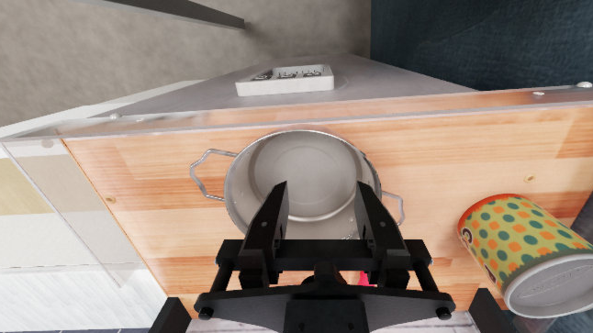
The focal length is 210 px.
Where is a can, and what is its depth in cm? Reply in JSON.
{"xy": [544, 260], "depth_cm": 12.8}
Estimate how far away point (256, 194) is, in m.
0.18
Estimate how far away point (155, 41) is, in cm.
92.3
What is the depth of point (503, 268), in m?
0.14
